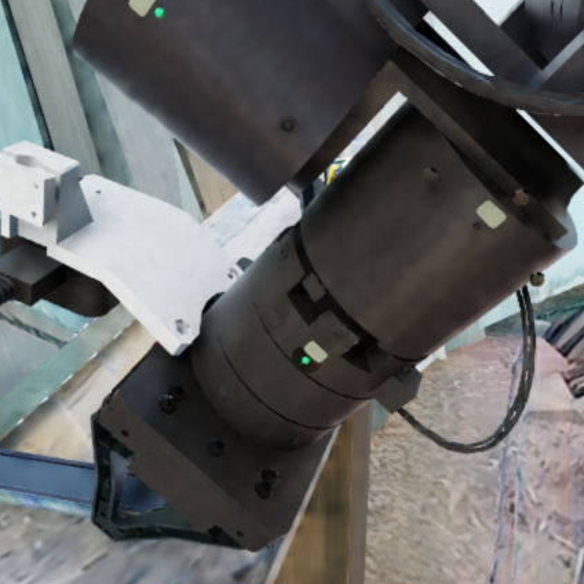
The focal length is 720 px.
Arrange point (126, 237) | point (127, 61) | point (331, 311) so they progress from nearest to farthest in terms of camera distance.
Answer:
point (127, 61) < point (331, 311) < point (126, 237)

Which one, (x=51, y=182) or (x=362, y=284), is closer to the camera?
(x=362, y=284)

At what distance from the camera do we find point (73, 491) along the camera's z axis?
0.291 metres

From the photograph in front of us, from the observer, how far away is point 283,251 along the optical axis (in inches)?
7.98

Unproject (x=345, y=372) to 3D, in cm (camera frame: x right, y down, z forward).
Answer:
(1.5, 2.3, 19.9)

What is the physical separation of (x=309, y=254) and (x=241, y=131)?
40 millimetres

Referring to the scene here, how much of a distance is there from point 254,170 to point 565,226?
2.97 inches

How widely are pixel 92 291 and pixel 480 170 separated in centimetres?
13.0

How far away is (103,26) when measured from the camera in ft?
0.534

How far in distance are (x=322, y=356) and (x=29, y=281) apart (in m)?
0.093

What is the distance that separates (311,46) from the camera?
0.531ft

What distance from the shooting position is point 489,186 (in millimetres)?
167

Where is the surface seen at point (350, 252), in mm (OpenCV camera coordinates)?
(15, -10, 184)

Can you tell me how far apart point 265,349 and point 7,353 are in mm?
647

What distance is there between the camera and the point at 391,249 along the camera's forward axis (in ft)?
0.584

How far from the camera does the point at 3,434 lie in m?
0.342

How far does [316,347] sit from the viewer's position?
0.640ft

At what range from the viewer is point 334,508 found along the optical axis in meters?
0.655

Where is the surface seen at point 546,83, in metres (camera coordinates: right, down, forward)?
(0.049, -0.040, 0.144)

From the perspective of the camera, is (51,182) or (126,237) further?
(126,237)

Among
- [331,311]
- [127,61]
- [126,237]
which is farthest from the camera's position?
[126,237]
